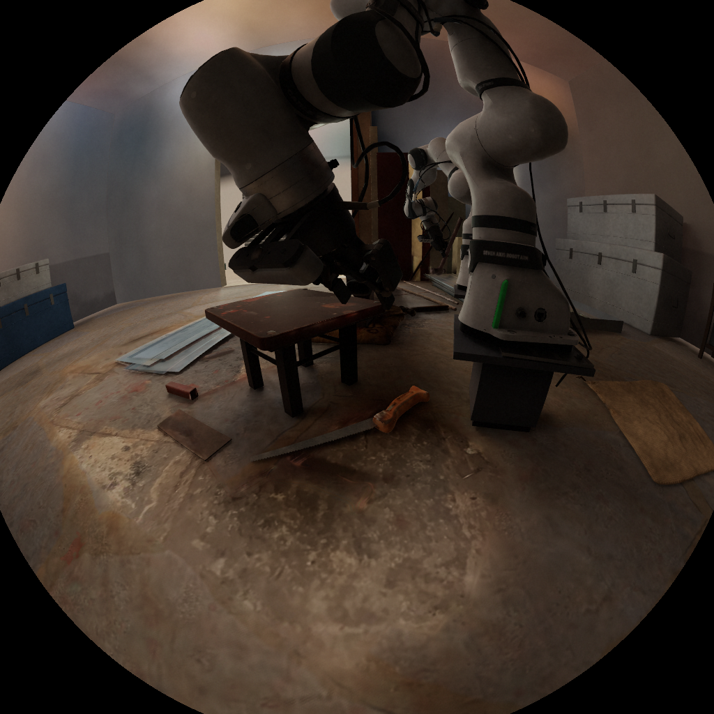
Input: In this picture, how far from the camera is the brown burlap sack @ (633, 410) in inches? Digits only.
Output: 15.9
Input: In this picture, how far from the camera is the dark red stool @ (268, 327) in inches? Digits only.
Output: 15.8
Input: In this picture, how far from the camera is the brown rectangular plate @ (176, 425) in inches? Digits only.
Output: 18.0
